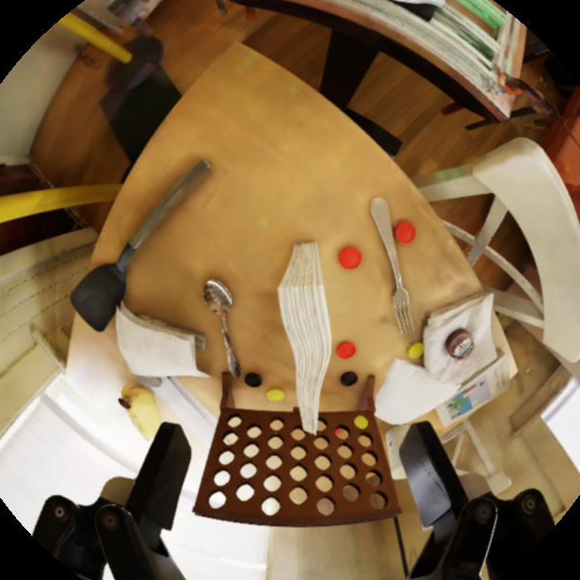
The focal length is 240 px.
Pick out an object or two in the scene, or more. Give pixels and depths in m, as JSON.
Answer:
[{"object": "white napkin", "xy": [143, 342], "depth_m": 0.324}, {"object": "small brown thumb piano", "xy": [461, 347], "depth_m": 0.346}, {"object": "chair", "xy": [561, 264], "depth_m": 0.189}, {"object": "brown game rack", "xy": [306, 511], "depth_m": 0.214}, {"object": "black spatula", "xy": [93, 298], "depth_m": 0.321}]

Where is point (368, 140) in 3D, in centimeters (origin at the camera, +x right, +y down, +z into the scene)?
(10.2, -19.3, 26.6)

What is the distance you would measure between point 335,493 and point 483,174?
1.376ft

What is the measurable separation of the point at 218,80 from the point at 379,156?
24.1cm

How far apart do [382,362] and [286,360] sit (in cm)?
16.8

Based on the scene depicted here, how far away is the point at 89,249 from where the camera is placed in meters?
0.950

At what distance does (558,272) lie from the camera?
203mm

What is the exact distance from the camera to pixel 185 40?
0.664 meters

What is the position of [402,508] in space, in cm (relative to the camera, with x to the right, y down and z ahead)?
(61.7, 119.4, 85.3)

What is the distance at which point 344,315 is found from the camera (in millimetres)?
360

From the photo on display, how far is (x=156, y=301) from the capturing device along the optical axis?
35.8 centimetres

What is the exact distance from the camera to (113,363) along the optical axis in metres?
0.418

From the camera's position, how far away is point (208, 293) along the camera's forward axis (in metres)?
0.341

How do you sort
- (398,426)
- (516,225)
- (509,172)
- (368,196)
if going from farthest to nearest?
(516,225) → (398,426) → (368,196) → (509,172)

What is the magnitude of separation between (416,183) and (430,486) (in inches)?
16.86

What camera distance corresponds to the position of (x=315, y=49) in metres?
0.713

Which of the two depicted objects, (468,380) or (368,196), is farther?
(468,380)

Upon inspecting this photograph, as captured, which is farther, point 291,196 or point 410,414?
point 410,414
